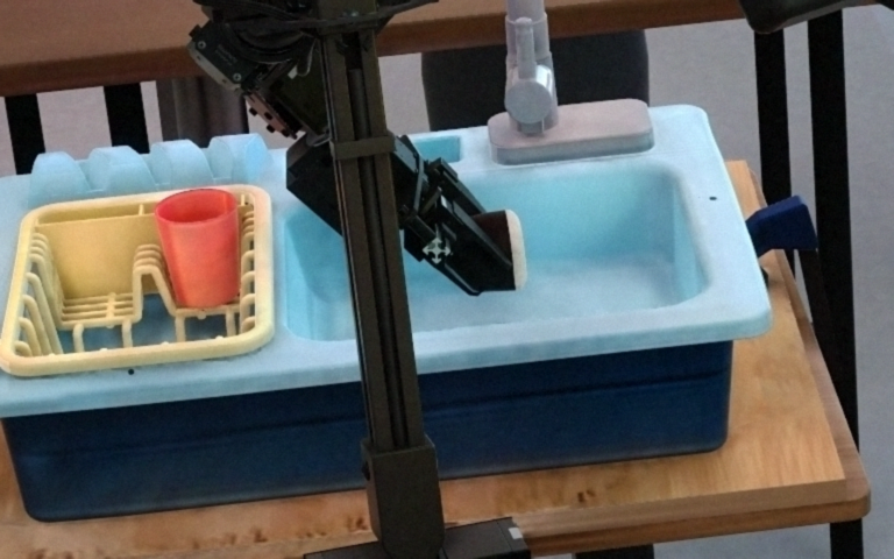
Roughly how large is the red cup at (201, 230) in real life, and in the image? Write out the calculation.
Real size ≈ 6.2 cm
Endpoints: (191, 189), (220, 305)
Apparent size = √((220 − 191)² + (305 − 189)²) = 120 px
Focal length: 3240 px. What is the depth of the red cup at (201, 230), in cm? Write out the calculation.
Distance from the camera = focal length × real size ÷ apparent size = 3240 × 6.2 ÷ 120 = 167.4 cm
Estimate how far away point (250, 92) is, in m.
1.570
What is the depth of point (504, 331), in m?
1.541
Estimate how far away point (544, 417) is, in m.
1.564
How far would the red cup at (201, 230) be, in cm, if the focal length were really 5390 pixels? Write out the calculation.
Distance from the camera = focal length × real size ÷ apparent size = 5390 × 6.2 ÷ 120 = 278.5 cm
